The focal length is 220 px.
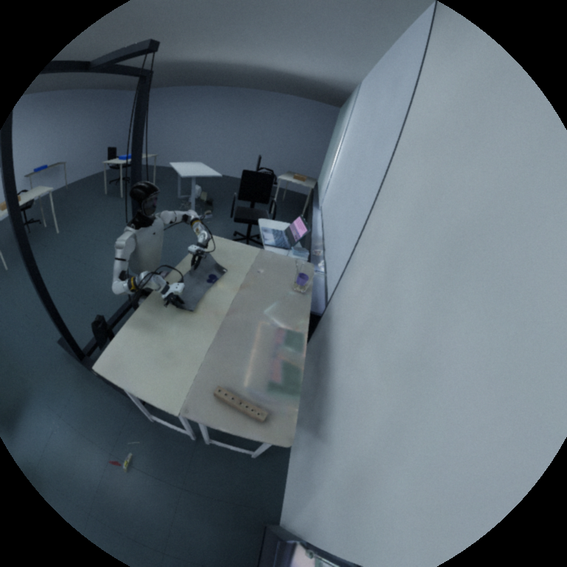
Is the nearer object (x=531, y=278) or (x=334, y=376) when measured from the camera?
(x=531, y=278)

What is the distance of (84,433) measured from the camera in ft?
2.593

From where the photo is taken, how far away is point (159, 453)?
929 millimetres

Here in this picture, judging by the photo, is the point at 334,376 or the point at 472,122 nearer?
the point at 472,122

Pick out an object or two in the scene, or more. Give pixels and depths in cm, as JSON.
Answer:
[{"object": "laptop", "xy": [299, 230], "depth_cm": 196.3}, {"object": "clear container", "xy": [297, 285], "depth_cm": 122.4}, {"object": "wooden block", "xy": [229, 401], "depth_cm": 64.9}]

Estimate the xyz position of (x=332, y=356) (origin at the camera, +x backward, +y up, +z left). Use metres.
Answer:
(-1.089, -0.380, -0.254)

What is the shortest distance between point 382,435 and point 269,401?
1.330 feet

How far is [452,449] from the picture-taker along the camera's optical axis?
0.780 ft

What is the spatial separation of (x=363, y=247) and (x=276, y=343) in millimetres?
645

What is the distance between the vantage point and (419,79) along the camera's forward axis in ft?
1.949

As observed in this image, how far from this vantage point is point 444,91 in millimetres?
431

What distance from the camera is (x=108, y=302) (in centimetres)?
167.1

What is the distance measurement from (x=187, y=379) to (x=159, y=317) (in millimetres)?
327

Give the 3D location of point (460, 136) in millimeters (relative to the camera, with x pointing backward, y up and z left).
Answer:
(-391, 420, -506)

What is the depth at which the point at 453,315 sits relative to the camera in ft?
1.248

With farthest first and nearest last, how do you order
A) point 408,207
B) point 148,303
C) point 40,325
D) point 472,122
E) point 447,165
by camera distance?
1. point 40,325
2. point 148,303
3. point 408,207
4. point 447,165
5. point 472,122

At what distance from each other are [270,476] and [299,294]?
1.170 metres

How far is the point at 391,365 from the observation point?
563mm
